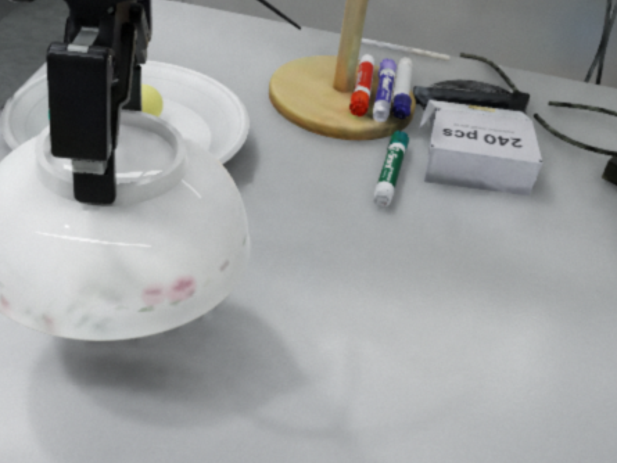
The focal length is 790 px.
(1) Does the camera see the white cardboard box @ 498,165 at a greater distance than pixel 121,318?
a: Yes
b: No
Solution: a: Yes
(2) What distance is there between the white cardboard box @ 498,165 and the wooden stand @ 325,93?
a: 0.572m
b: 0.353m
c: 0.218m
d: 0.927m
Solution: c: 0.218m
(3) Work out how far the green marker @ 386,194 is from the camera's viewpoint.
a: 0.381m
b: 2.866m
c: 0.746m
d: 1.463m
Solution: c: 0.746m
(4) which one is more distant the wooden stand @ 325,93 or the white bowl @ 45,239
a: the white bowl
b: the wooden stand
Solution: b: the wooden stand
(5) Quick one: depth of pixel 45,83?
a: 1.693m
b: 0.806m
c: 0.384m
d: 3.555m
Solution: b: 0.806m
(6) From the camera's point of view, is pixel 531,187 more than 1m away?
a: Yes
b: No
Solution: b: No
(7) Depth estimate for pixel 46,236, please.
a: 0.453m
b: 0.322m
Solution: a: 0.453m
